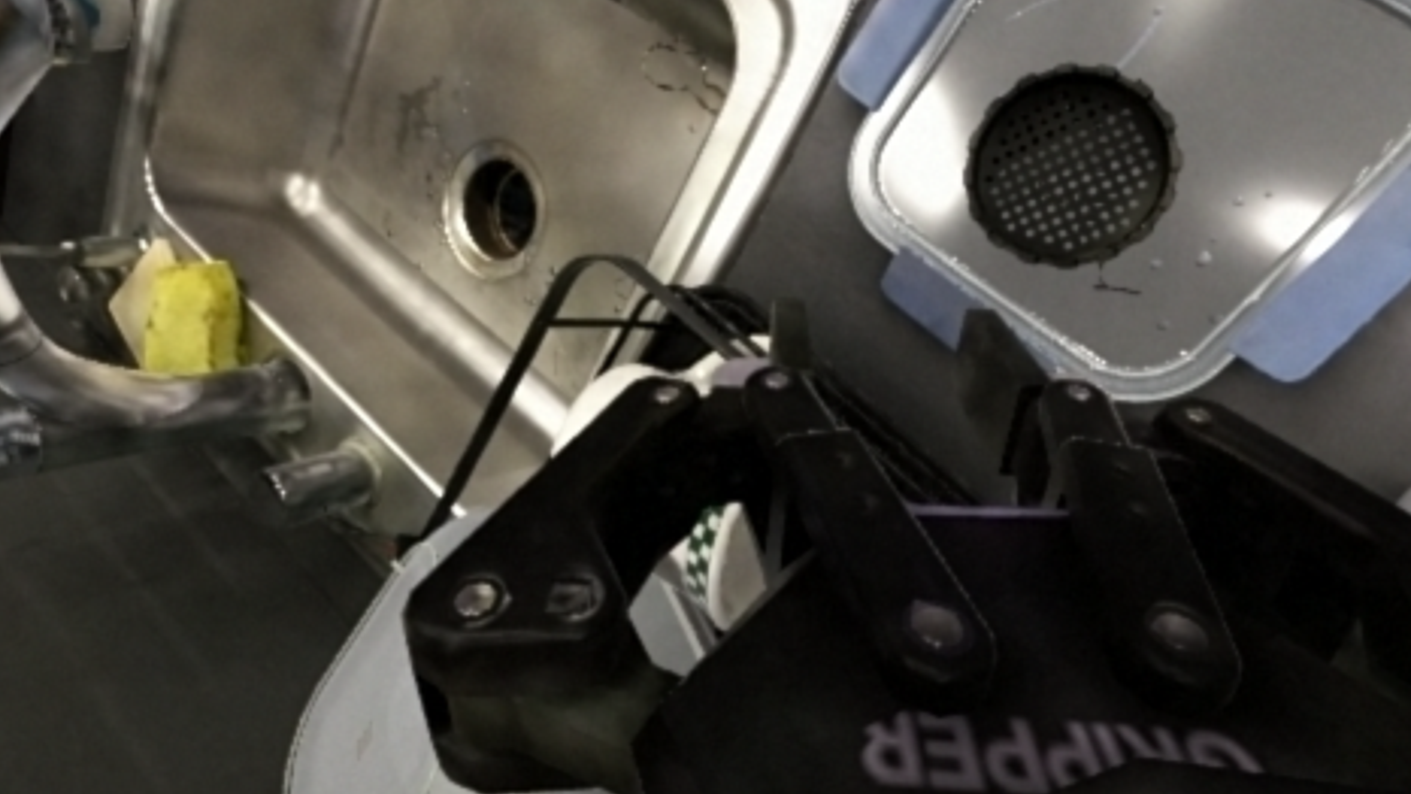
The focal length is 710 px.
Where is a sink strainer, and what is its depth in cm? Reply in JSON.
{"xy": [1037, 110], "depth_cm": 27.5}
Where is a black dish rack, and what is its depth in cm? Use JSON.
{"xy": [504, 392], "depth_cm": 27.4}
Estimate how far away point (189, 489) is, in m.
0.573
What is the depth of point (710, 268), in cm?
36.2
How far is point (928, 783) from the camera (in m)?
0.063
